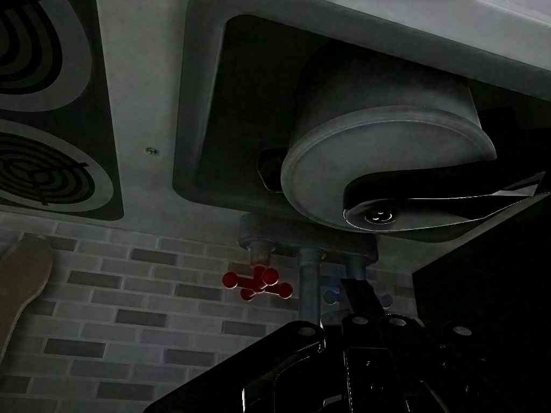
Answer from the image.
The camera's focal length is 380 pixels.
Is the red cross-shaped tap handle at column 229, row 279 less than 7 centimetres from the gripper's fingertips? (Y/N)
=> N
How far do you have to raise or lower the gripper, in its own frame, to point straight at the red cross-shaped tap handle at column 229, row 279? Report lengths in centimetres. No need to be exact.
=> 4 down
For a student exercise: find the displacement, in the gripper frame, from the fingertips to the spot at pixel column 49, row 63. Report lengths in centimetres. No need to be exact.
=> 15 left, 11 up, 4 forward
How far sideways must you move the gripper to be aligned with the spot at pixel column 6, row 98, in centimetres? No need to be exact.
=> 19 left
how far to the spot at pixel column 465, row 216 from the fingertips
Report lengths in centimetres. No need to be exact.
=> 10
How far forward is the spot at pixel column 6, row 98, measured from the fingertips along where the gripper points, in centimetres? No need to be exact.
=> 6
